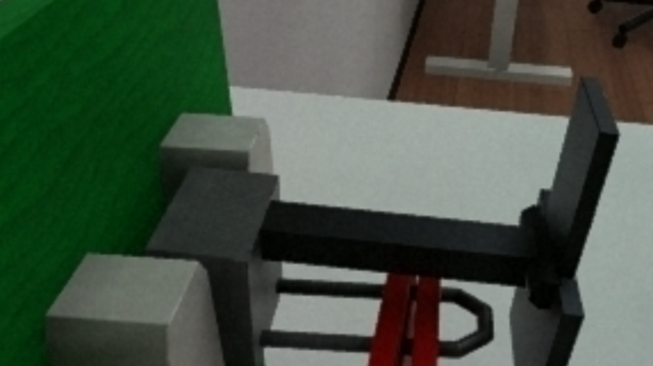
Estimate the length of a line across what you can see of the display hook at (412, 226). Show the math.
True span ~ 8.1 cm
Edge pixels: (186, 173), (577, 266)
Span in pixels = sqrt((577 - 186)**2 + (266 - 173)**2) = 402 px
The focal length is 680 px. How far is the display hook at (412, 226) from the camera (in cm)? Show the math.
Depth = focal length * true span / span in pixels = 680 * 8.1 / 402 = 13.7 cm
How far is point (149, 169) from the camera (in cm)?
14.3
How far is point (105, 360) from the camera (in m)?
0.11
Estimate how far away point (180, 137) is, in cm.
15.0
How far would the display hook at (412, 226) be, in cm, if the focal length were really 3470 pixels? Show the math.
Depth = focal length * true span / span in pixels = 3470 * 8.1 / 402 = 69.9 cm
